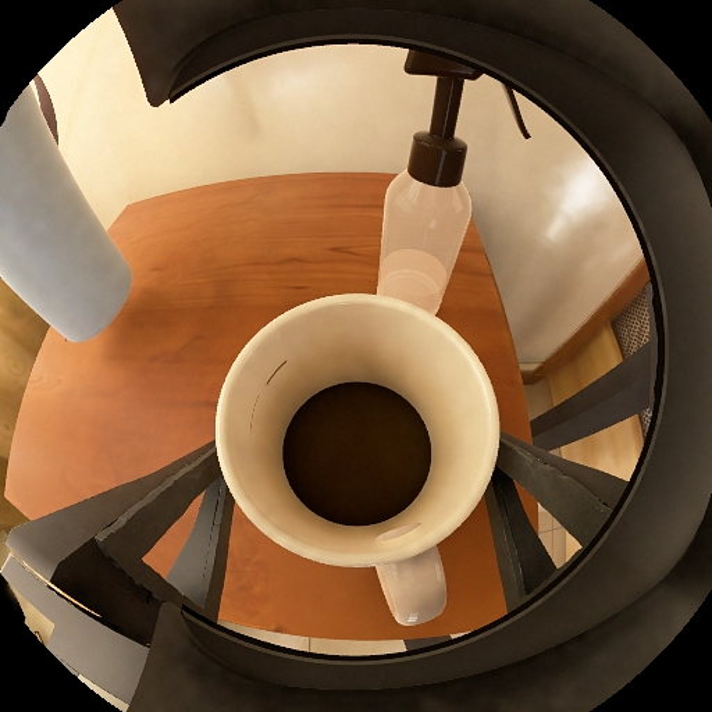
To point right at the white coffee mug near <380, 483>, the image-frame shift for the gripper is down.
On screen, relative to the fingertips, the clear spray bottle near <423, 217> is higher.
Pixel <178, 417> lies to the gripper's left.
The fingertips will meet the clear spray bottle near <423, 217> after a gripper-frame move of 3.3 cm right, 7.6 cm up and 7.2 cm forward.
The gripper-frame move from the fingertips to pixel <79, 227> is 17.7 cm left, 9.6 cm up and 7.0 cm forward.
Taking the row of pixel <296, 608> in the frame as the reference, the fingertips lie above it.
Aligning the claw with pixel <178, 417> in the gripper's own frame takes 12.3 cm left and 4.2 cm down.
